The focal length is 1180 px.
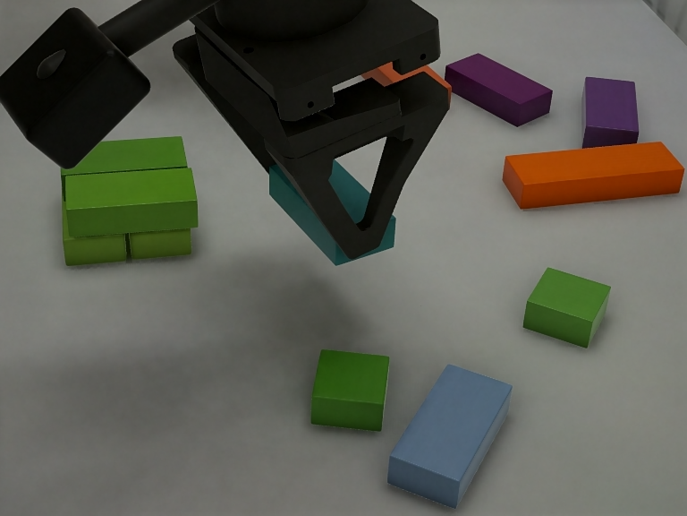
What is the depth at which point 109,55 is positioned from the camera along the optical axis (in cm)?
38.3

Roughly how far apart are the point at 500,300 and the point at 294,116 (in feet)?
0.564

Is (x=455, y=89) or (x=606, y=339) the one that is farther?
(x=455, y=89)

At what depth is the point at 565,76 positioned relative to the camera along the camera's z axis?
27.82 inches

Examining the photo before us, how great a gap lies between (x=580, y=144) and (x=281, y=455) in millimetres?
282

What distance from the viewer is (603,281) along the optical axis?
0.543 metres

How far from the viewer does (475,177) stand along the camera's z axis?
24.05 inches

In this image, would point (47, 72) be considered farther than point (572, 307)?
No

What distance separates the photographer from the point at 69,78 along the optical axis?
0.386 meters

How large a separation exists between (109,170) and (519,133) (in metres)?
0.231

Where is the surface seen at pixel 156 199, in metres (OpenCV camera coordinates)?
(-0.083, -0.026, 0.528)

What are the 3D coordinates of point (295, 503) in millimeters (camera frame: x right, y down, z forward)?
(-17, 89, 427)

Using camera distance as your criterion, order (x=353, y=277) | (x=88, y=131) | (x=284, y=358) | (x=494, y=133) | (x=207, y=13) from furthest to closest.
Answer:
(x=494, y=133) > (x=353, y=277) > (x=284, y=358) > (x=207, y=13) > (x=88, y=131)

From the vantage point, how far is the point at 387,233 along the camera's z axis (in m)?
0.481

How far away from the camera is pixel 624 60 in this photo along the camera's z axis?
2.385 feet

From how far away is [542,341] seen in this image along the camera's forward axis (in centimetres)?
50.6

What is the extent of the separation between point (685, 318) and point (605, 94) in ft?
0.586
